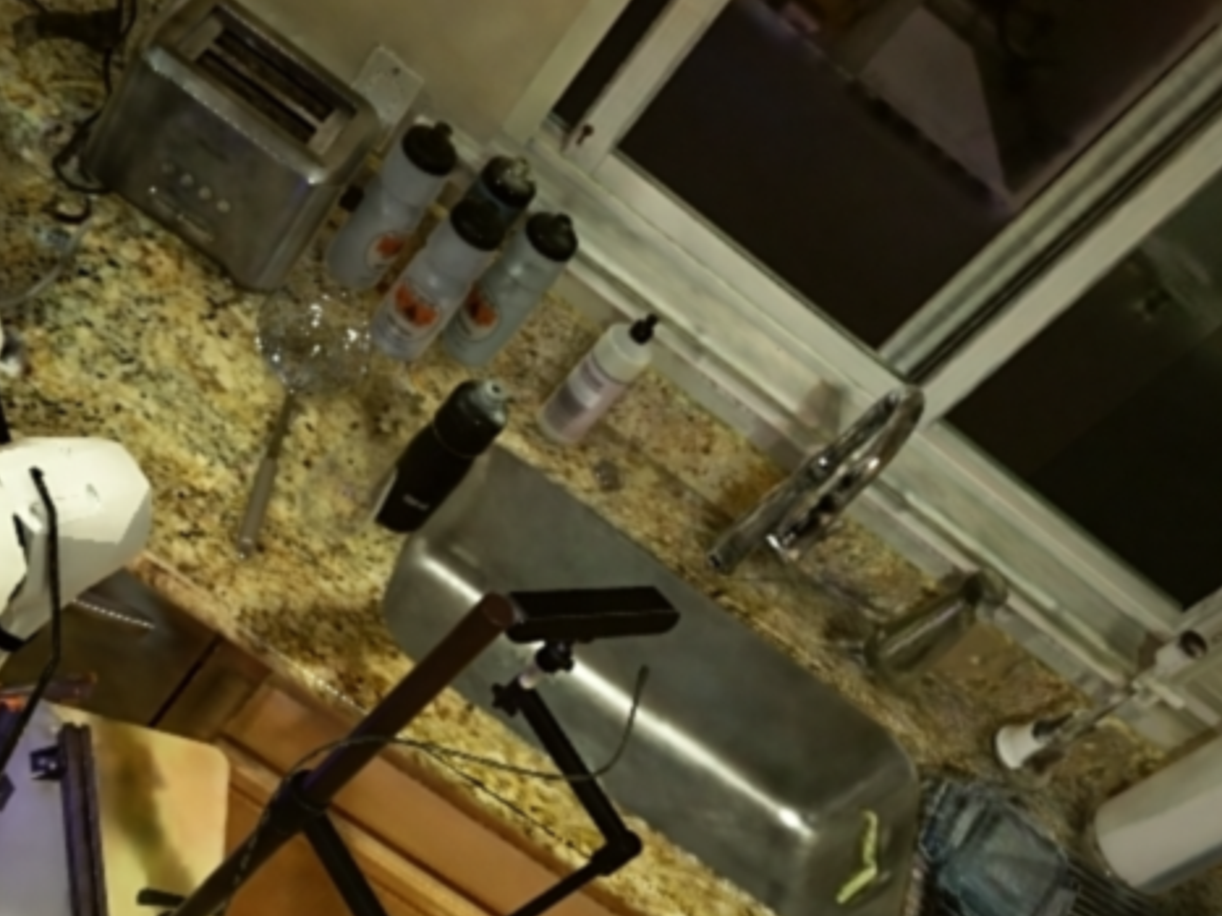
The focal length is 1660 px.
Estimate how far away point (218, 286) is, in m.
1.897
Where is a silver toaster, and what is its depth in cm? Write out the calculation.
Location: (187, 137)
Edge pixels: (128, 61), (331, 214)
Size in pixels = √((331 - 128)² + (214 - 61)²) = 254 px
Physical size ≈ 26.1 cm
Depth = focal length · physical size / size in pixels = 1660 · 26.1 / 254 = 170.6 cm
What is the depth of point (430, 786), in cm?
177.8
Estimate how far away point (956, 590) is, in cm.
209.6
